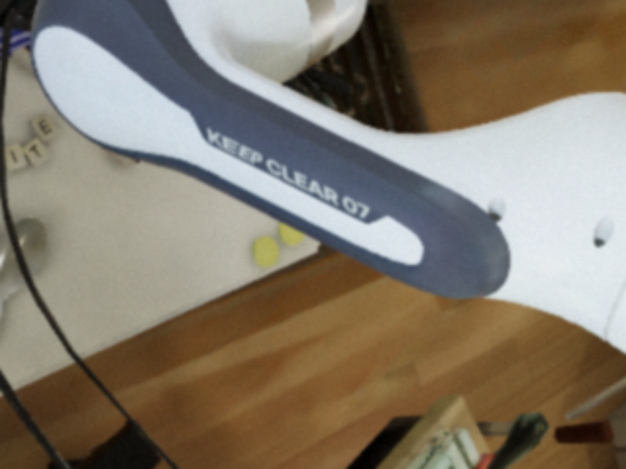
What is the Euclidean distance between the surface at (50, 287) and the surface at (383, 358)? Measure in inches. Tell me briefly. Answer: Roughly 47.7 in.
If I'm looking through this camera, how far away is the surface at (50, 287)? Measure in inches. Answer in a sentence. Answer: I'd estimate 41.4 in.
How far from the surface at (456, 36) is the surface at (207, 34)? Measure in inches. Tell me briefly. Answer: Around 78.0 in, point to point.
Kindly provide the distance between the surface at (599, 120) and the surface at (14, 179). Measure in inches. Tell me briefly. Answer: Somewhere around 25.6 in.
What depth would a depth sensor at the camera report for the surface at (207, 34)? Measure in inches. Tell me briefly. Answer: Around 21.7 in.
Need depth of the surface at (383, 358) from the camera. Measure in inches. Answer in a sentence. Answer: It's about 86.4 in away.
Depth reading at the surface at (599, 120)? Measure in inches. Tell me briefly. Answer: Depth: 20.1 in.
